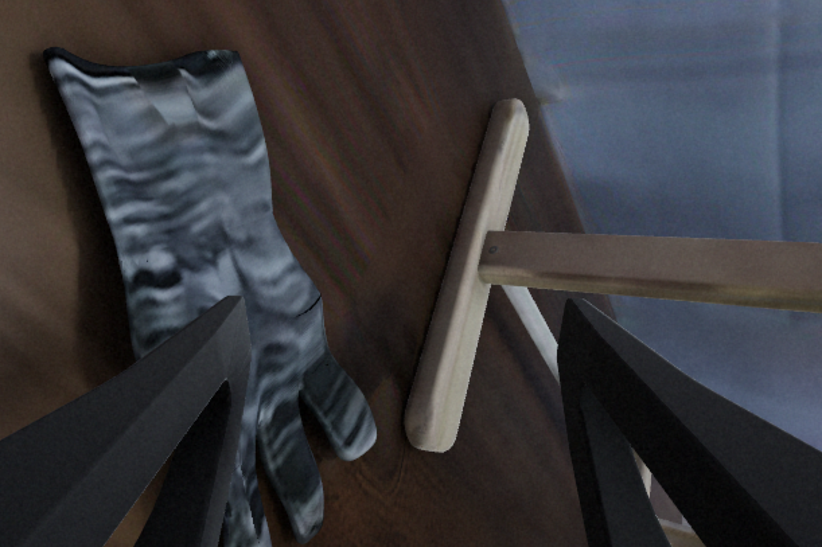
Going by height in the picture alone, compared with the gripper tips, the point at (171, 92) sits higher.
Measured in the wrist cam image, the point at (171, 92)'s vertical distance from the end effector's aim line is 0.005 m up.
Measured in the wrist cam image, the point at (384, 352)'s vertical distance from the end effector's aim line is 0.135 m down.
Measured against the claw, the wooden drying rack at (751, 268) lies right.
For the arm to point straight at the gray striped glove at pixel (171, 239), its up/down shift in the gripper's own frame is 0.026 m down.
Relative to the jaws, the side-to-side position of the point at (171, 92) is 0.069 m left.
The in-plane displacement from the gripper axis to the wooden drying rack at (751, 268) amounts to 0.149 m right and 0.093 m down.
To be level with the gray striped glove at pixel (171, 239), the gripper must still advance 0.063 m.
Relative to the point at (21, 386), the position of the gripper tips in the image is higher.
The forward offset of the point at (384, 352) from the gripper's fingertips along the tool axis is 0.132 m.
